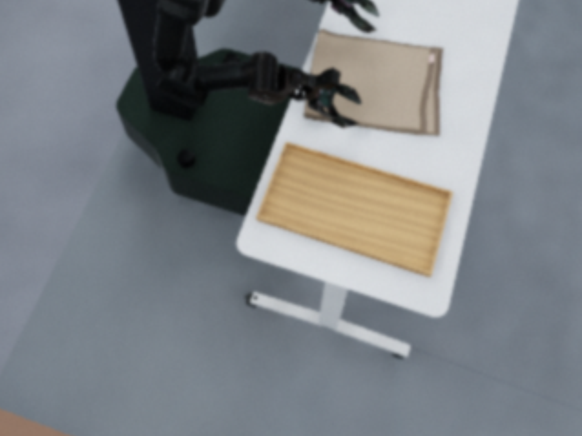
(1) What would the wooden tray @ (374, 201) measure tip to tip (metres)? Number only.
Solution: 0.49
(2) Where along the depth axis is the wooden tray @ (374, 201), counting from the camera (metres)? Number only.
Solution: 2.00
